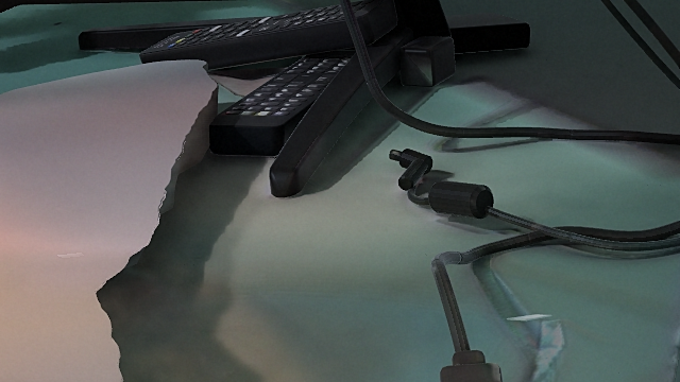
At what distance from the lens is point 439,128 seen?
0.741 meters

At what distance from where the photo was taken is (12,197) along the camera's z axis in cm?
62.0

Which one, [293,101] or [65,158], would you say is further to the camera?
[293,101]

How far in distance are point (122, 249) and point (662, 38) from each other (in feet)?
0.925

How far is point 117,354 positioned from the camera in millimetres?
466

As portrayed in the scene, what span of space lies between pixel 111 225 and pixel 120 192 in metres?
0.033

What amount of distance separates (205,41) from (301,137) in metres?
0.207

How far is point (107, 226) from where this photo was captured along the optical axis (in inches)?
24.30

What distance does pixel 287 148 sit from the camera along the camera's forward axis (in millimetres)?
723

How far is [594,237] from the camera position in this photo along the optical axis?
608mm

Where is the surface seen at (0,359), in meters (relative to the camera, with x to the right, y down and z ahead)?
(-0.107, 0.053, 0.464)

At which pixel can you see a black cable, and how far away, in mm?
(477, 366), 465 mm

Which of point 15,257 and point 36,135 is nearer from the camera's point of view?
point 15,257

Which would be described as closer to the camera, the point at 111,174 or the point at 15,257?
the point at 15,257

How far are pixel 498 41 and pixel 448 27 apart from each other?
4.0cm

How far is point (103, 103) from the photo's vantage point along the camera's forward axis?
763 mm

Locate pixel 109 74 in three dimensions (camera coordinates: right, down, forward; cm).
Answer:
(-13.0, -6.6, 82.8)

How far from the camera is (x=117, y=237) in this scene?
23.86 inches
